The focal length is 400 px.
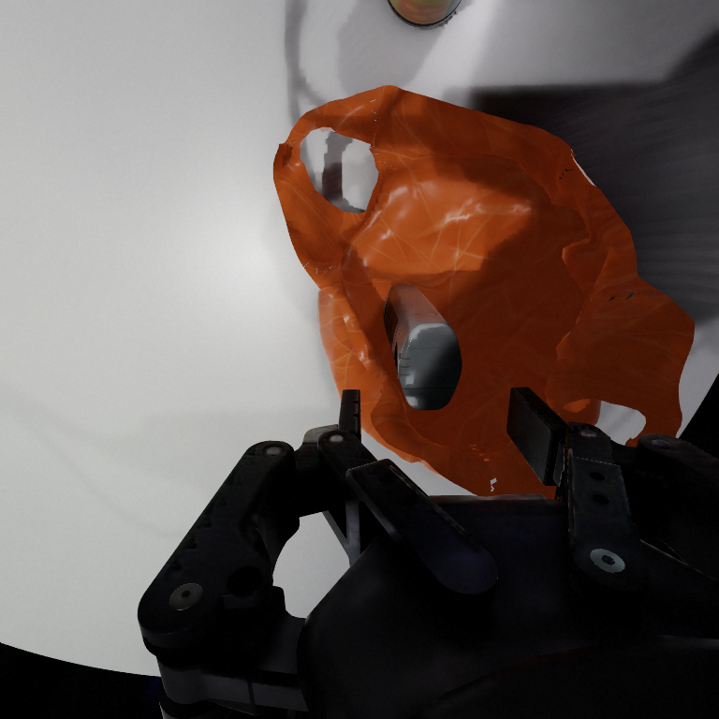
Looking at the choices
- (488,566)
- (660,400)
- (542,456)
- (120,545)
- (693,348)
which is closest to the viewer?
(488,566)

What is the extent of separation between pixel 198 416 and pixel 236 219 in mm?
161

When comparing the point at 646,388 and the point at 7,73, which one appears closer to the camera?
the point at 646,388

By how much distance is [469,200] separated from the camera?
0.267m

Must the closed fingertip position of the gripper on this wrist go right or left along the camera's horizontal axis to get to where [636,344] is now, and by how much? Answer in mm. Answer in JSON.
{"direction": "right", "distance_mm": 91}

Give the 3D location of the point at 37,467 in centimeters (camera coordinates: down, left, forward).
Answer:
(9.4, 27.9, 34.6)

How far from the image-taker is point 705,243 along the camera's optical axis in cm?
29.0

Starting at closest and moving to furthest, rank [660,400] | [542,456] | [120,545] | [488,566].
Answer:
[488,566] → [542,456] → [660,400] → [120,545]

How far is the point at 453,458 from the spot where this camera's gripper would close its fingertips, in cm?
5.4

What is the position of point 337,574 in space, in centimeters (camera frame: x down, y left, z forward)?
(21.1, 2.2, 39.2)

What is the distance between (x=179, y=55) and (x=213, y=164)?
6.2 centimetres

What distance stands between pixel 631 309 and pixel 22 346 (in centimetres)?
40.3

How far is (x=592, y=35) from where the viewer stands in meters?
0.246

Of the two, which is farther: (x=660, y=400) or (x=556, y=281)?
(x=556, y=281)

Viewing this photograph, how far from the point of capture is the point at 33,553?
0.378 metres

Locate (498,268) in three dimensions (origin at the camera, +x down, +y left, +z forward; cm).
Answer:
(-6.7, -10.2, 29.2)

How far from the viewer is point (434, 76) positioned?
0.828 ft

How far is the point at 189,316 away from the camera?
0.993 ft

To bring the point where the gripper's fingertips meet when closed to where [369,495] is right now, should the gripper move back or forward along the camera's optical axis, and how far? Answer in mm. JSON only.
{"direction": "back", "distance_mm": 83}

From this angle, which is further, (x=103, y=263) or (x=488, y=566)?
(x=103, y=263)

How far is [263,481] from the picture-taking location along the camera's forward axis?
0.329 ft

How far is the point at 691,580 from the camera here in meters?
0.073

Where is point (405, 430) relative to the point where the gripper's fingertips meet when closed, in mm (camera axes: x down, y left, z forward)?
(21, 4, 57)

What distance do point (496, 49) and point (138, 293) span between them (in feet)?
0.960

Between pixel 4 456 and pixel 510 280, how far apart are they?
44.2 centimetres

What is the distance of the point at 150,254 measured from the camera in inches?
11.29

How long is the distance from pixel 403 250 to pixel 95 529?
37.2cm
